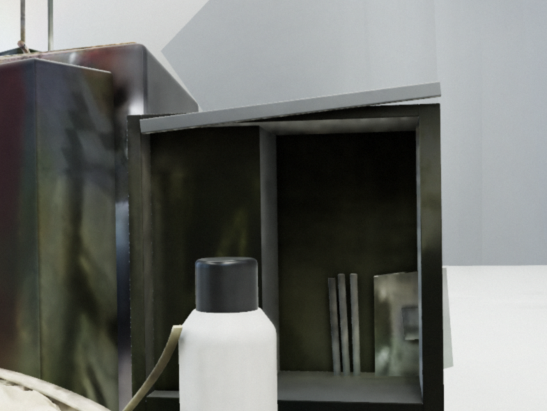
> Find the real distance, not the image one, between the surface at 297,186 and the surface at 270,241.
roughly 8.9 cm
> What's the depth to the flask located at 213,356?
I'd say 60.8 cm.
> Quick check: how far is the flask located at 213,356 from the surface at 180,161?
Close to 30.4 cm.
